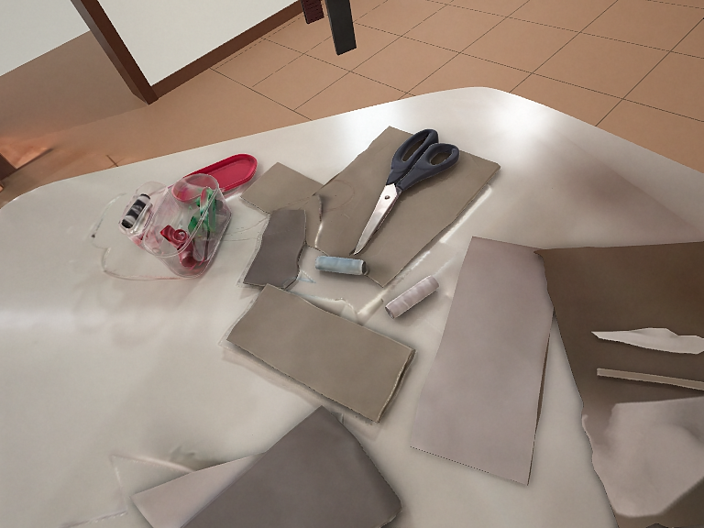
How much distance separates the camera from the dark grey fabric strip at pixel (275, 263)? Reply in plain English.
In camera coordinates, the dark grey fabric strip at pixel (275, 263) has a depth of 45.2 cm.
How far away from the viewer does the clear plastic box at pixel (181, 194) sit? Reply in plain English.
Looking through the camera, the clear plastic box at pixel (181, 194) is about 50.8 cm away.
Which has the larger depth value, the brown fabric rectangle at pixel (366, 362) or the blue handled scissors at pixel (416, 167)? Reply in plain English.
Of the two, the brown fabric rectangle at pixel (366, 362) and the blue handled scissors at pixel (416, 167), the farther is the blue handled scissors.
What's the camera depth reading for pixel (665, 398)? Reply in plain English.
The z-distance from the camera to pixel (665, 398) is 30.5 cm.
How far would I have to move to get from the long pale pink sheet at pixel (500, 337) to the blue handled scissors at pixel (416, 167) in a straight line? Reply in plain English.
The vector from the long pale pink sheet at pixel (500, 337) to the blue handled scissors at pixel (416, 167) has a length of 22.8 cm.
dist the brown fabric rectangle at pixel (366, 362) to the clear plastic box at pixel (181, 194)? Reply in plain English.
Measured in 3D, the distance from the brown fabric rectangle at pixel (366, 362) to the clear plastic box at pixel (181, 194) is 31.8 cm.
So how far away from us is pixel (676, 459) in this picture? Reply in plain English.
The estimated depth of pixel (676, 459) from the camera is 28.2 cm.
Is the separation between the long pale pink sheet at pixel (500, 337) and the camera under 20 cm? (Y/N)
N
